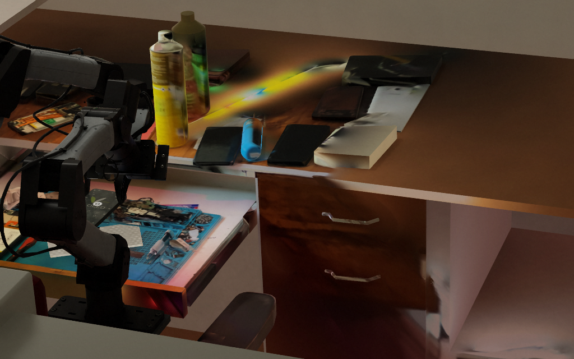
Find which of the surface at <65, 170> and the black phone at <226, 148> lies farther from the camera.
black phone at <226, 148>
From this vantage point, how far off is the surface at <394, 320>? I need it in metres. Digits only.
3.14
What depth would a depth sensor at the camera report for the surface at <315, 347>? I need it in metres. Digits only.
3.23
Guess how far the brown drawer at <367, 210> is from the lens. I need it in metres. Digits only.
3.05
